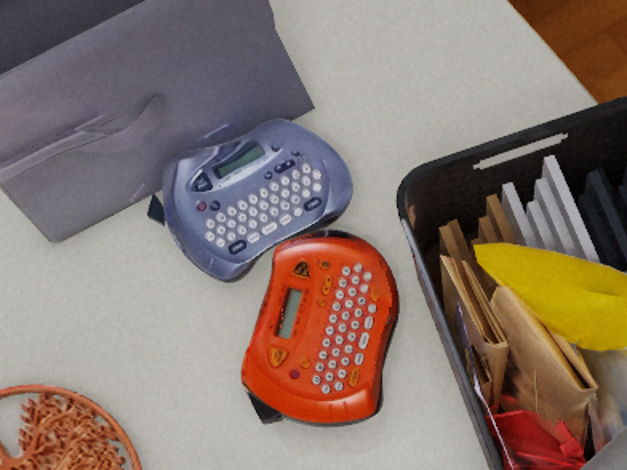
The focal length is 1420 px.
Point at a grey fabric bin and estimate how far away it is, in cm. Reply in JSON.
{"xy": [75, 56], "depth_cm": 110.9}
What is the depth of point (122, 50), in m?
1.131
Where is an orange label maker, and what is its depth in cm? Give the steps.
Pixel: (322, 326)
Opposite edges: (304, 424), (340, 230)
Size in the image = √((340 − 304)² + (424 − 230)²) = 197 px
Real size ≈ 16.8 cm
Distance from the camera = focal length × real size / size in the image = 1420 × 16.8 / 197 = 121.1 cm
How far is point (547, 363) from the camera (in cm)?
100.6
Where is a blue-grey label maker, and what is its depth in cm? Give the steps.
Pixel: (215, 183)
Opposite edges: (173, 237), (327, 142)
Size in the image = √((327 − 173)² + (237 − 142)²) = 181 px
Real size ≈ 15.9 cm
Distance from the camera = focal length × real size / size in the image = 1420 × 15.9 / 181 = 124.7 cm
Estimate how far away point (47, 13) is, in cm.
138.0
